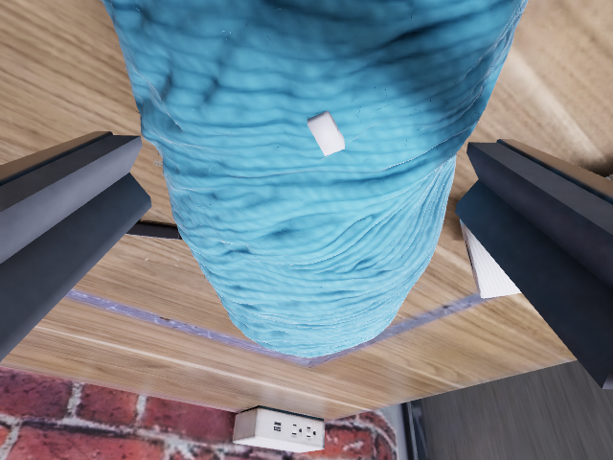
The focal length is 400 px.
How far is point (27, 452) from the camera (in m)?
0.49
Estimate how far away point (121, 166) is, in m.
0.09
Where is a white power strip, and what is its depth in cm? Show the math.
Pixel: (299, 430)
Endpoints: (234, 422), (324, 435)
Size in the image = sqrt((324 - 234)^2 + (435 - 422)^2) = 91 px
True size: about 15.4 cm
Depth = focal length * true size / size in the image = 400 * 15.4 / 91 = 67.7 cm
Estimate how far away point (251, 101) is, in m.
0.08
